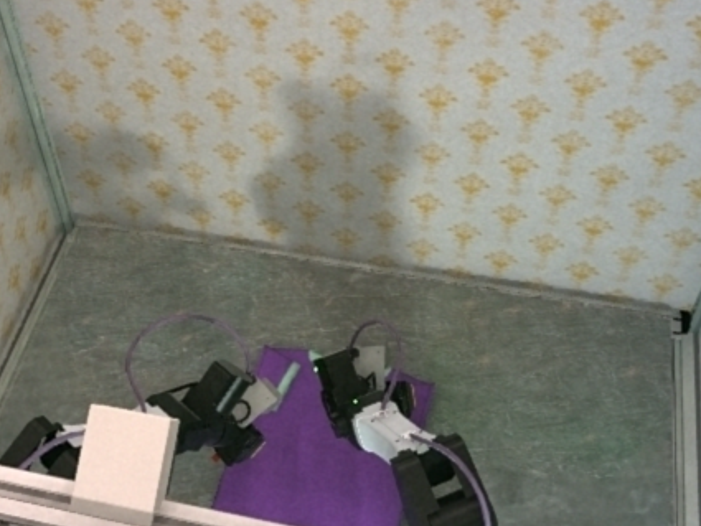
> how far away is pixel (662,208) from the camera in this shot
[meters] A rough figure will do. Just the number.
1.8
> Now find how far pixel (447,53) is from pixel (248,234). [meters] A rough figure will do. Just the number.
0.6
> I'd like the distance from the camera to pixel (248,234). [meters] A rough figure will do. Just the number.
2.0
